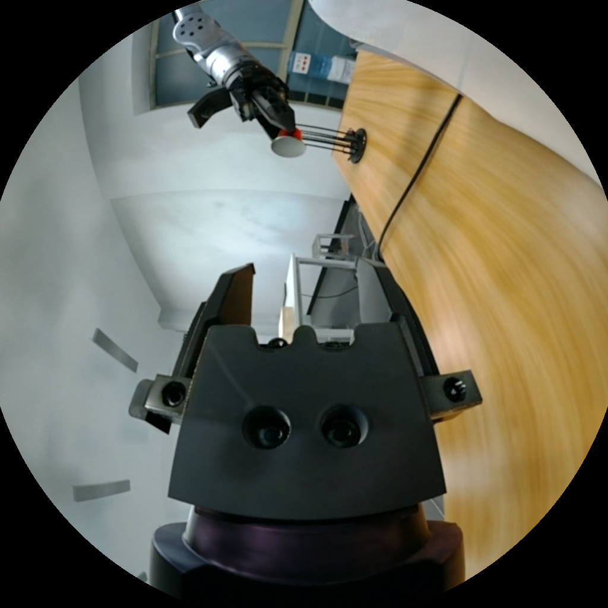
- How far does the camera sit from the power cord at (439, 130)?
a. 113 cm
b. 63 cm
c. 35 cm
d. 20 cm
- d
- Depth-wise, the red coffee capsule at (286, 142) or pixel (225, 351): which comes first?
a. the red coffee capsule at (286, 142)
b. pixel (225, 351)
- b
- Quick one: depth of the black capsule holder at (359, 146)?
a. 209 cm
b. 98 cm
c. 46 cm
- c
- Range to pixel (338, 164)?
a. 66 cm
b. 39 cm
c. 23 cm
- a
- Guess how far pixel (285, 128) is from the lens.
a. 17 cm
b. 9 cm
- a
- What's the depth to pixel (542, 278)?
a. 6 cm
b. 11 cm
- b
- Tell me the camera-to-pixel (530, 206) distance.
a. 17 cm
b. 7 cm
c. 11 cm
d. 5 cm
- c
